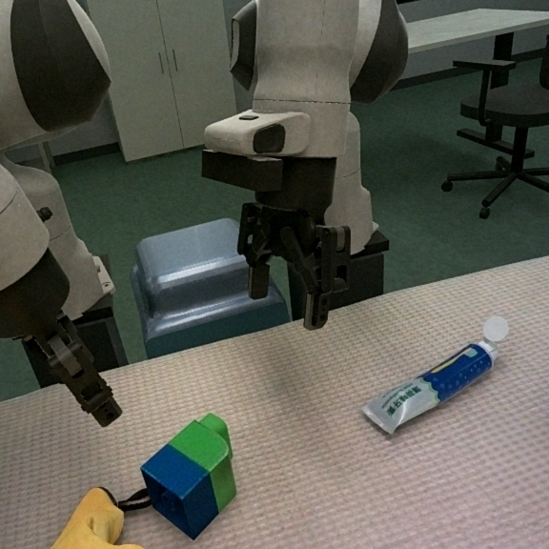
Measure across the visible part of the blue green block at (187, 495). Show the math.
Real size ≈ 9.1 cm
Opposite edges: (146, 461), (215, 518)
Size in pixels = √((215 - 146)² + (518 - 461)²) = 89 px
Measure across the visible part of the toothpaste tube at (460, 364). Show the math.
Real size ≈ 20.0 cm
Opposite edges: (375, 424), (508, 331)
Size in pixels = √((508 - 375)² + (424 - 331)²) = 162 px
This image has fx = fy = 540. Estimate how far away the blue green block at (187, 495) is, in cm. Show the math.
Distance = focal length × real size / size in pixels = 540 × 9.1 / 89 = 55.2 cm
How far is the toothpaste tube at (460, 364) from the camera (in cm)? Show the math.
Distance = focal length × real size / size in pixels = 540 × 20.0 / 162 = 66.7 cm
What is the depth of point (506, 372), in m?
0.661
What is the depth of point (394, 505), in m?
0.532
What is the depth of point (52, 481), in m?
0.619
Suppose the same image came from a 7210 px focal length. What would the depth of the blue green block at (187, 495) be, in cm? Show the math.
Distance = focal length × real size / size in pixels = 7210 × 9.1 / 89 = 737.2 cm
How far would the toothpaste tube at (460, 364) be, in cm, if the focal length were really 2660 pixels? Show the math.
Distance = focal length × real size / size in pixels = 2660 × 20.0 / 162 = 328.4 cm
